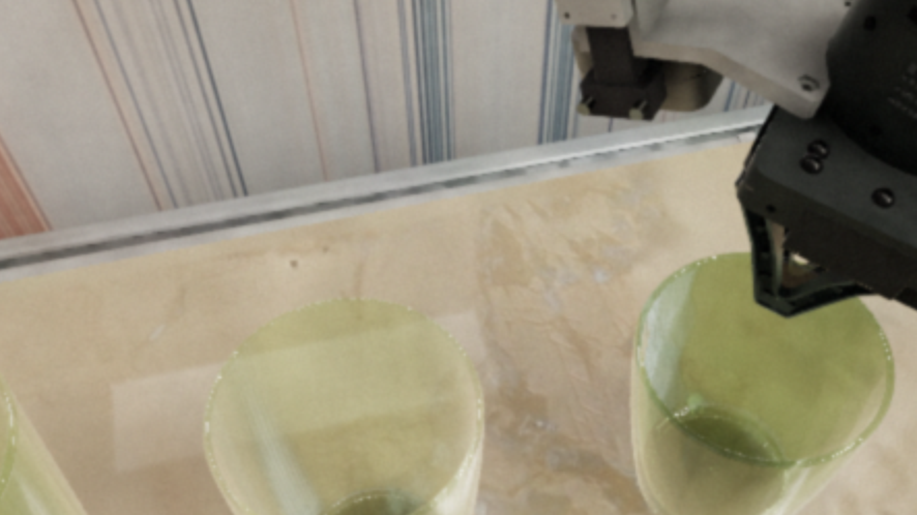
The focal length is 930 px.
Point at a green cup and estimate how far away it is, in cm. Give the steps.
Position in the image: (704, 464)
Opposite edges: (631, 359), (856, 454)
Apparent size = √((856 - 631)² + (454 - 359)²) = 244 px
True size ≈ 7.3 cm
Distance = focal length · true size / apparent size = 930 · 7.3 / 244 = 27.8 cm
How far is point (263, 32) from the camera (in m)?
0.435
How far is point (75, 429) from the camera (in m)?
0.382
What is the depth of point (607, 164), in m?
0.493
